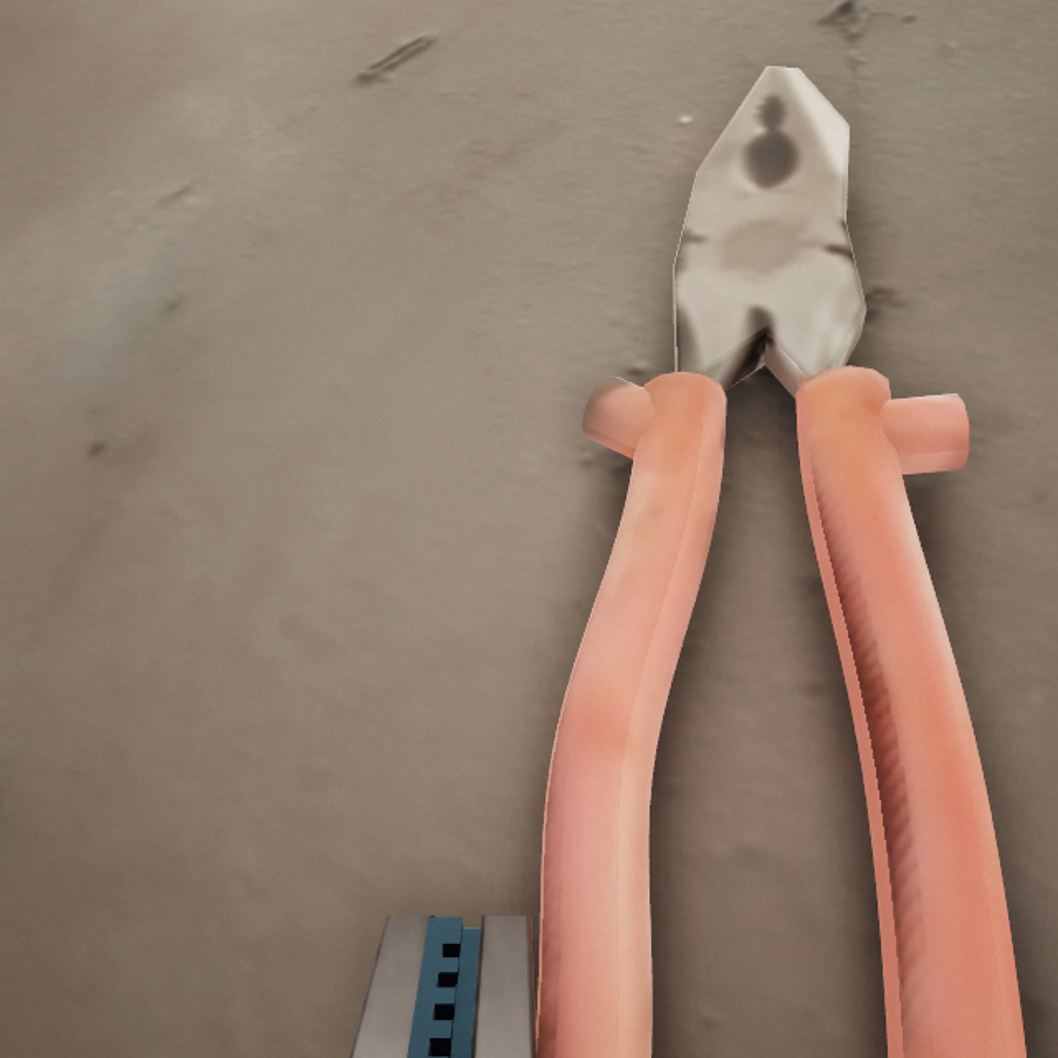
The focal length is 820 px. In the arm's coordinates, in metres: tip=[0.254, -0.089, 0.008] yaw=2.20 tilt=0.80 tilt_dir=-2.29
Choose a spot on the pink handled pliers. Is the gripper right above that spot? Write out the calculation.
Pink handled pliers: at (772, 275)
Spot straight below the gripper: (497, 991)
Gap right in the picture ~ 0.052 m
Gap up in the picture ~ 0.112 m
Picture right, in the arm's axes = (cos(yaw), sin(yaw)) = (cos(2.20), sin(2.20)) = (-0.589, 0.808)
Picture up, in the arm's axes = (-sin(yaw), cos(yaw)) = (-0.808, -0.589)
Move = gap right * picture right + gap up * picture up = 0.052 * (-0.589, 0.808) + 0.112 * (-0.808, -0.589) = (-0.121, -0.024) m
Target = tip + move = (0.254, -0.089) + (-0.121, -0.024) = (0.133, -0.113) m
Distance to move = sqrt((-0.121)**2 + (-0.024)**2) = 0.123 m
Lined up (within 0.02 m)? 0.123 >= 0.02, so no
